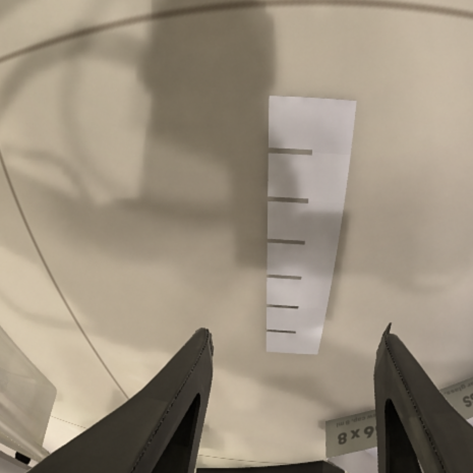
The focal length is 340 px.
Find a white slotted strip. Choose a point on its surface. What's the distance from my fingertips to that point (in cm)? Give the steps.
Where the fingertips would meet: pixel (296, 345), depth ≈ 9.8 cm
White slotted strip: pixel (289, 116), depth ≈ 11.2 cm
Ahead = object depth − fingertip depth = 11.2 − 9.8 = 1.4 cm
Right of the fingertips ≈ -0.1 cm
Down from the fingertips ≈ -7.3 cm
Total distance = √(ahead² + right² + down²) = √(1.4² + (-0.1)² + (-7.3)²) = 7.4 cm
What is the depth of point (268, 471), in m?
0.308
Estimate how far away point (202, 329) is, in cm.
9.6
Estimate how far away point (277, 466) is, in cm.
30.9
